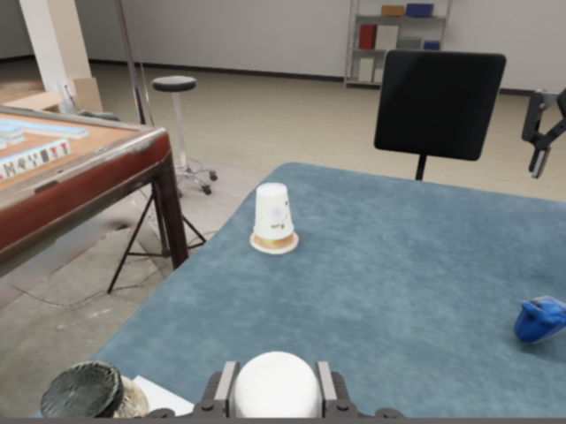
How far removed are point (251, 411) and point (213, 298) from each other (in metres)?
0.423

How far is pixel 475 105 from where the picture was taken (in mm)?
1466

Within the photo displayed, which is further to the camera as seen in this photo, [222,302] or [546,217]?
[546,217]

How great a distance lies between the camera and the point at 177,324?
537 mm

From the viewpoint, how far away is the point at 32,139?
1.221 metres

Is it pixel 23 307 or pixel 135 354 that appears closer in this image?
pixel 135 354

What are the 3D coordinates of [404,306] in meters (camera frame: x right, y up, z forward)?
(0.183, -0.142, 0.573)

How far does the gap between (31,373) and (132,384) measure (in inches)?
49.88

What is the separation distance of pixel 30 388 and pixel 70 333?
0.240m

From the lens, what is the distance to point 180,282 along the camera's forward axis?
61.6 centimetres

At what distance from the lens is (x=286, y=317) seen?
550 millimetres

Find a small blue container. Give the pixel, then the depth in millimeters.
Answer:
[550,317], 453 millimeters

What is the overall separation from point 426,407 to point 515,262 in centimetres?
36.7

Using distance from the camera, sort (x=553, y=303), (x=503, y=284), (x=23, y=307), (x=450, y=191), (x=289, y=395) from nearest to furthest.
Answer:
(x=289, y=395)
(x=553, y=303)
(x=503, y=284)
(x=450, y=191)
(x=23, y=307)

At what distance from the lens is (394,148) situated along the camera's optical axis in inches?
64.97

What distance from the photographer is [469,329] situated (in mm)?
534

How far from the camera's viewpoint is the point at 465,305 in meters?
0.575

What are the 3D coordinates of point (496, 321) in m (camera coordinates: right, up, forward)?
(0.307, -0.157, 0.548)
